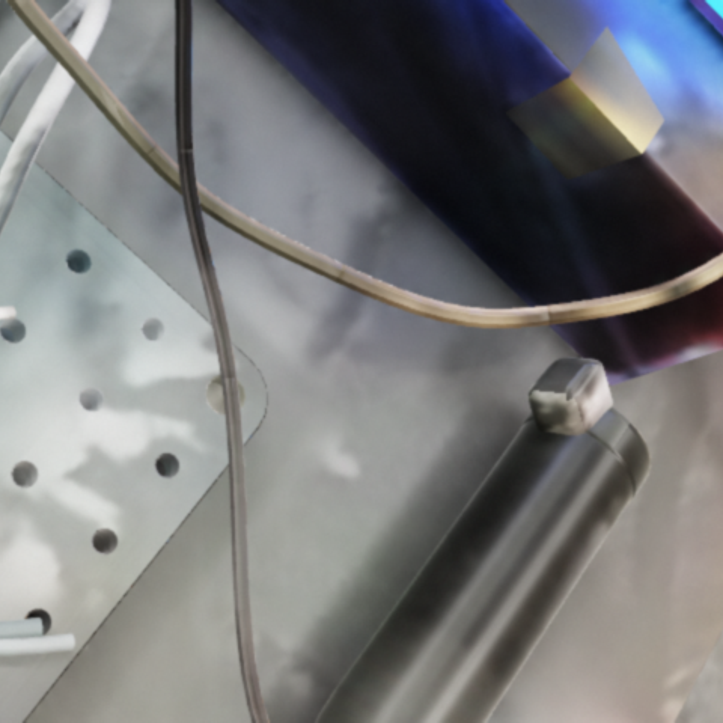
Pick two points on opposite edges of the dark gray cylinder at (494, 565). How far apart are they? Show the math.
Physical size ≈ 3.8 cm
Opposite edges: (445, 534), (559, 608)
Size in the image = √((559 - 445)² + (608 - 534)²) = 136 px
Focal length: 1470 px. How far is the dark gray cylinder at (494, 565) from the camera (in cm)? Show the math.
Depth = focal length × physical size / size in the image = 1470 × 3.8 / 136 = 41.1 cm
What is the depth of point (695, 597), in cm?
48.7
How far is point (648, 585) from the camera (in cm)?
47.7
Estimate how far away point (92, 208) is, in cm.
39.8
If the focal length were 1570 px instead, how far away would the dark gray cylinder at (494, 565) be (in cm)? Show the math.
Depth = focal length × physical size / size in the image = 1570 × 3.8 / 136 = 43.9 cm
